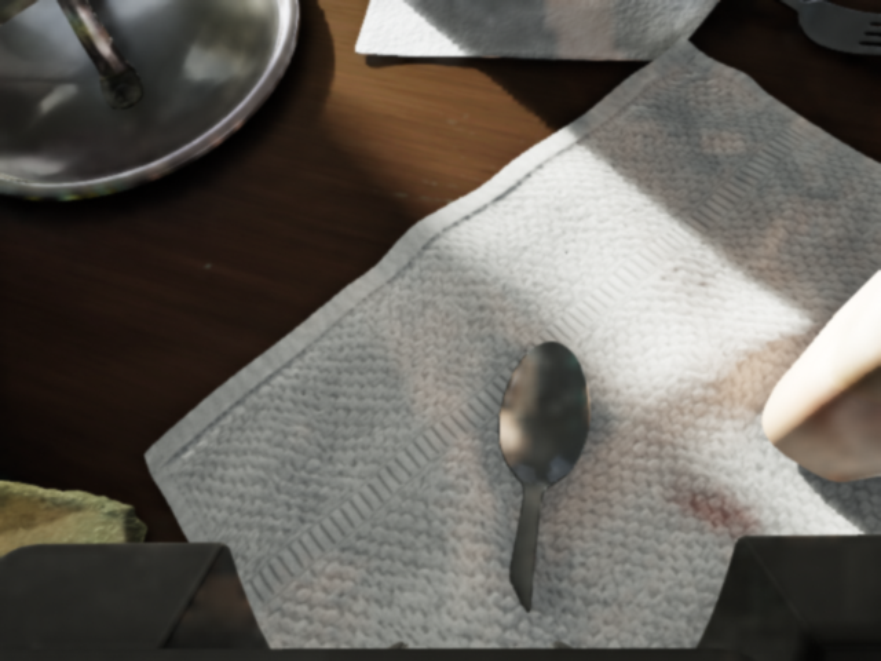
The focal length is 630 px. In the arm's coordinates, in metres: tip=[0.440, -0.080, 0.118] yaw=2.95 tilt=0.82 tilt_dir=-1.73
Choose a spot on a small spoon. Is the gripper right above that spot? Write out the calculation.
Small spoon: at (552, 424)
Going straight down, the gripper lands at: (482, 652)
Gap right in the picture ≈ 0.025 m
Gap up in the picture ≈ 0.069 m
Picture right, in the arm's axes = (cos(yaw), sin(yaw)) = (cos(2.95), sin(2.95)) = (-0.982, 0.190)
Picture up, in the arm's axes = (-sin(yaw), cos(yaw)) = (-0.190, -0.982)
Move = gap right × picture right + gap up × picture up = 0.025 × (-0.982, 0.190) + 0.069 × (-0.190, -0.982) = (-0.038, -0.063) m
New position = tip + move = (0.440, -0.080) + (-0.038, -0.063) = (0.402, -0.143) m
Length of the move = √((-0.038)² + (-0.063)²) = 0.074 m
Lined up (within 0.02 m)? 0.074 ≥ 0.02, so no
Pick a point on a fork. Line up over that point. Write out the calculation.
Fork: at (843, 26)
Going straight down, the gripper lands at: (482, 652)
Gap right in the picture ≈ 0.169 m
Gap up in the picture ≈ 0.251 m
Picture right, in the arm's axes = (cos(yaw), sin(yaw)) = (cos(2.95), sin(2.95)) = (-0.982, 0.190)
Picture up, in the arm's axes = (-sin(yaw), cos(yaw)) = (-0.190, -0.982)
Move = gap right × picture right + gap up × picture up = 0.169 × (-0.982, 0.190) + 0.251 × (-0.190, -0.982) = (-0.214, -0.214) m
New position = tip + move = (0.440, -0.080) + (-0.214, -0.214) = (0.226, -0.294) m
Length of the move = √((-0.214)² + (-0.214)²) = 0.303 m
Already lined up (within 0.02 m)? 0.303 ≥ 0.02, so no
